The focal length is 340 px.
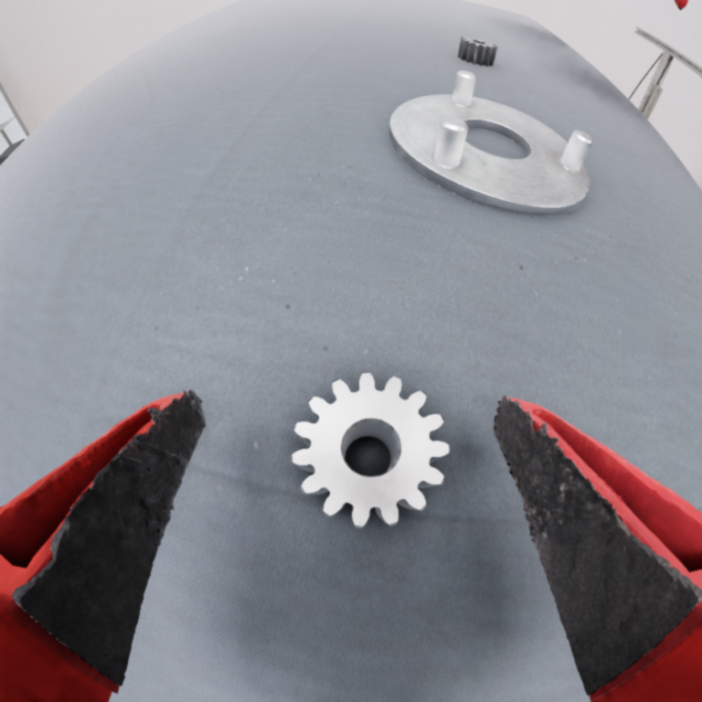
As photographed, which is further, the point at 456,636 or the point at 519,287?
the point at 519,287

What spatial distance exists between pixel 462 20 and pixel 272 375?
2.390 feet

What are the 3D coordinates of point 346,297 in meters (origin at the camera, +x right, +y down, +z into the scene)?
(-0.002, -0.021, 0.136)

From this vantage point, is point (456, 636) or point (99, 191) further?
point (99, 191)

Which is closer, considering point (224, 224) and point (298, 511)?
point (298, 511)

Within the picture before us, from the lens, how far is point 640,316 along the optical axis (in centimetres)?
13.2

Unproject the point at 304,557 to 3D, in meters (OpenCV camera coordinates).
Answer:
(-0.015, 0.066, 0.096)

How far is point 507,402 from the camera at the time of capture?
0.070 meters

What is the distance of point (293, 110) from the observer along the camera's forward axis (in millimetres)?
208

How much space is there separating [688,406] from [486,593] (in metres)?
0.137

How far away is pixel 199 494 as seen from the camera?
10.4 centimetres

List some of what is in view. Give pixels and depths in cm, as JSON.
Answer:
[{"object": "silver gear", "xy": [322, 458], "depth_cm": 8.5}, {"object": "silver carrier plate", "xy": [441, 151], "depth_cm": 15.5}]

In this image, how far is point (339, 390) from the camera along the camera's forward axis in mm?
93

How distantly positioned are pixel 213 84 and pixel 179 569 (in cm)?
37.8

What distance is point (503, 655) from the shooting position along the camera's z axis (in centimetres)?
7.7

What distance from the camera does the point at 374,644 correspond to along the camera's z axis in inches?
3.25

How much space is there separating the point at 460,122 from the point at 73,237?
23.7cm

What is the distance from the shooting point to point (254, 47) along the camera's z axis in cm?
30.4
